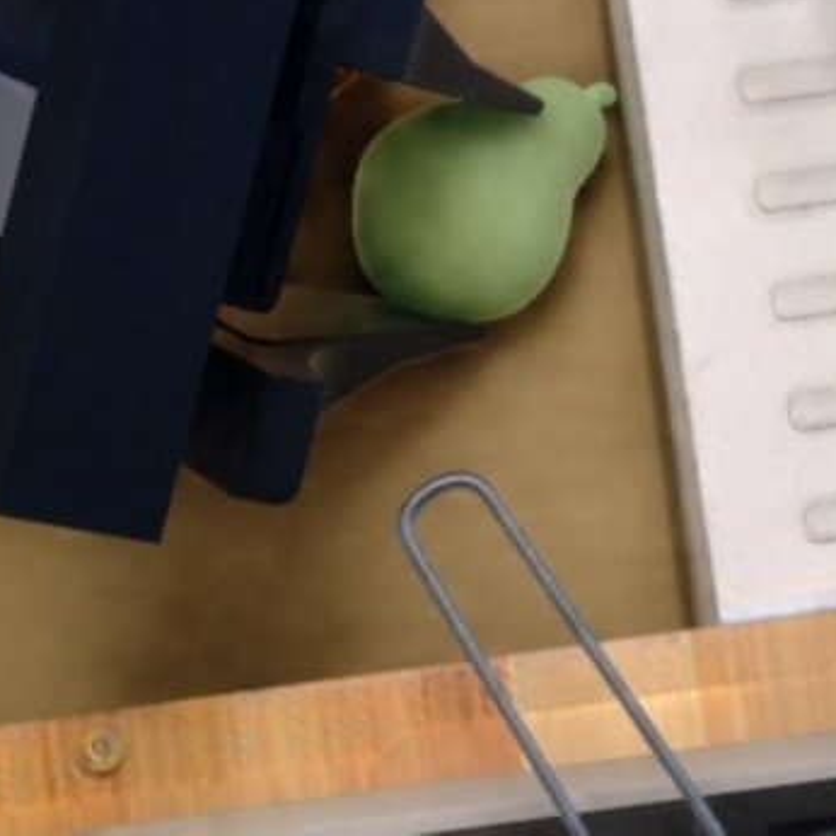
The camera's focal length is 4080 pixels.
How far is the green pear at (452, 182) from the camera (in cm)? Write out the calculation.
Physical size ≈ 3.9 cm
Endpoints: (360, 159), (572, 212)
Size in pixels = sqrt((572 - 360)^2 + (212 - 159)^2) = 219 px
Distance from the camera = focal length * physical size / size in pixels = 4080 * 3.9 / 219 = 72.7 cm
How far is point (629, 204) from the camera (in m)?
0.760
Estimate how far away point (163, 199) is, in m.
0.563
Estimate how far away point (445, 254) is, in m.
0.721
